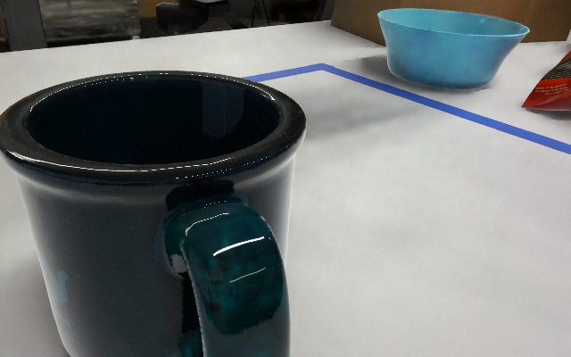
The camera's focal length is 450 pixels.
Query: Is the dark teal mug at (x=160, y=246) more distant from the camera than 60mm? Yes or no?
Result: yes
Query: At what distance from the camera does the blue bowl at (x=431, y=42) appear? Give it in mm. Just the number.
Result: 489
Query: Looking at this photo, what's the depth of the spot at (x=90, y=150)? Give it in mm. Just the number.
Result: 190
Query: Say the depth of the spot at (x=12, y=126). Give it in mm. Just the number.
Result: 140
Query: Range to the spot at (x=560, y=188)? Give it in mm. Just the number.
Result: 324
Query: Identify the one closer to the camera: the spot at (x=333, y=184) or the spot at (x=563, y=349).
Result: spot at (x=563, y=349)
